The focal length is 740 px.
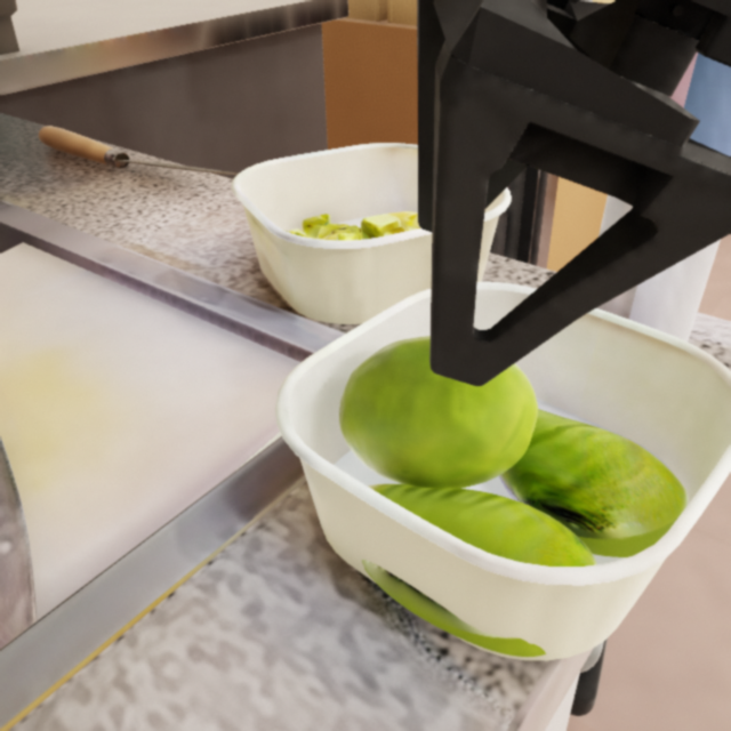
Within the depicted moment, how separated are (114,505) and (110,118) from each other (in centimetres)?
86.1

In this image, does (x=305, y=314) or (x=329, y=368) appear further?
(x=305, y=314)

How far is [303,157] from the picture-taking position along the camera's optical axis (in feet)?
1.447

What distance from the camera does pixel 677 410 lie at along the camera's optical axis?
26.8 centimetres

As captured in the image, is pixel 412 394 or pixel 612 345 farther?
pixel 612 345

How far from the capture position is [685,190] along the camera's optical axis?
0.139 metres

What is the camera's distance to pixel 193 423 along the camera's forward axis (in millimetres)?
328

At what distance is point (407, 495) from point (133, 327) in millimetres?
214

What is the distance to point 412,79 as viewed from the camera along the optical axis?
1944 millimetres

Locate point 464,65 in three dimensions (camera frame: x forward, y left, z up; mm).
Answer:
(128, -17, 52)

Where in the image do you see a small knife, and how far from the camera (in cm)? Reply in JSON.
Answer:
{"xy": [55, 139], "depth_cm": 60.2}

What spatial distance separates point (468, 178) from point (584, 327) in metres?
0.158

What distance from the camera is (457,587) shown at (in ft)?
0.666

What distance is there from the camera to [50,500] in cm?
29.9

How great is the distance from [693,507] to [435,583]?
0.072 metres

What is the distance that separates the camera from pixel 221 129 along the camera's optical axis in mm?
1175

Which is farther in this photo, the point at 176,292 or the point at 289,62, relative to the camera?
the point at 289,62

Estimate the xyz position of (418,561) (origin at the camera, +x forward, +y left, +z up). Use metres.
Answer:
(0.209, -0.015, -0.055)
